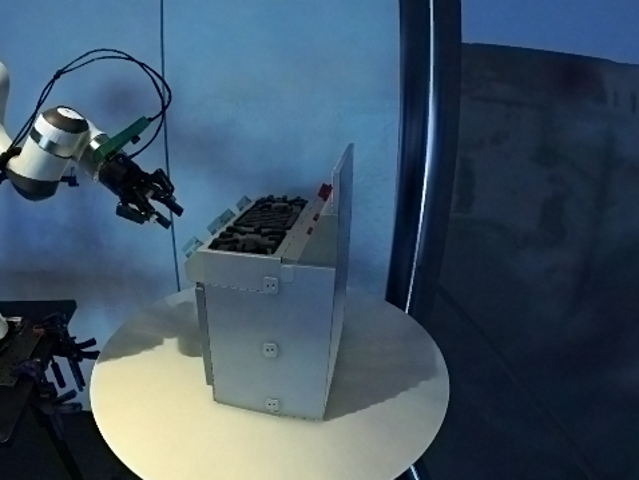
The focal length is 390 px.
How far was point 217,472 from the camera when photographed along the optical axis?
61.0cm

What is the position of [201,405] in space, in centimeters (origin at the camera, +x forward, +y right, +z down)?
(77.0, -24.9, 36.6)

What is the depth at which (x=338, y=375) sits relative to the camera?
90.3 cm

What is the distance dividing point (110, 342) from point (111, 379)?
0.525 feet

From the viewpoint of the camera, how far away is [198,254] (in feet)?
2.154

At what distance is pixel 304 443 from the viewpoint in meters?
0.699

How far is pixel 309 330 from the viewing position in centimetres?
67.6

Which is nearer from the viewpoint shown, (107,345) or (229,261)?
(229,261)

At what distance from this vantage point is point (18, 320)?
846 millimetres

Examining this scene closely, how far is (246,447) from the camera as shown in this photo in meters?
0.677

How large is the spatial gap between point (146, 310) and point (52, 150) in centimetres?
67.5

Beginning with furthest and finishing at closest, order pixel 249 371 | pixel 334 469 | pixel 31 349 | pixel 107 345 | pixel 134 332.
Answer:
pixel 134 332 > pixel 107 345 > pixel 31 349 > pixel 249 371 > pixel 334 469

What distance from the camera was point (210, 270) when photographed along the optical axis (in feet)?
2.179

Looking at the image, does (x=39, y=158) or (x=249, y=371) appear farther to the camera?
(x=249, y=371)

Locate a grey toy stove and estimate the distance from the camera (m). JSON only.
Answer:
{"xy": [253, 321], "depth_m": 0.686}

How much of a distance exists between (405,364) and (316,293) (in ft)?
1.438

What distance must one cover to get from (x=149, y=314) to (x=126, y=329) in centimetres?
9.8

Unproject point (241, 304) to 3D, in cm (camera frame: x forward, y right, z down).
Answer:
(67.7, -13.8, 11.5)
